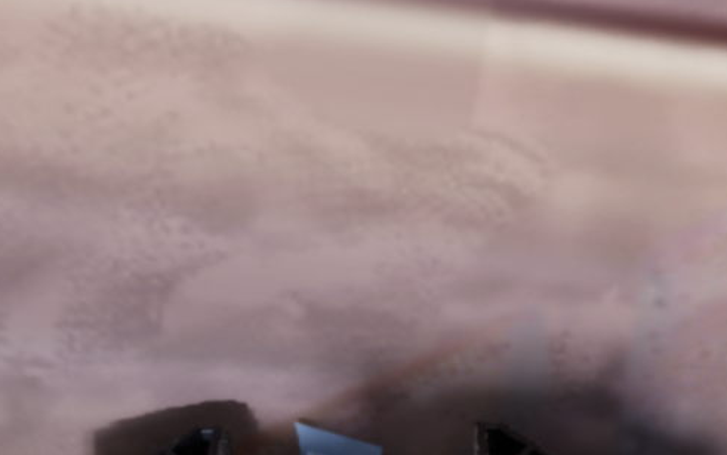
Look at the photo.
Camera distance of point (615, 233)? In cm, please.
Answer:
Approximately 15 cm.
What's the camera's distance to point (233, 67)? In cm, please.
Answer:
Around 14 cm.
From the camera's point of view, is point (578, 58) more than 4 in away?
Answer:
yes
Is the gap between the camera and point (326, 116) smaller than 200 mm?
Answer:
yes
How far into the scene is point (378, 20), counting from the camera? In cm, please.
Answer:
The depth is 13 cm.
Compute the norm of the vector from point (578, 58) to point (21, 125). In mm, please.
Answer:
Looks like 74 mm.
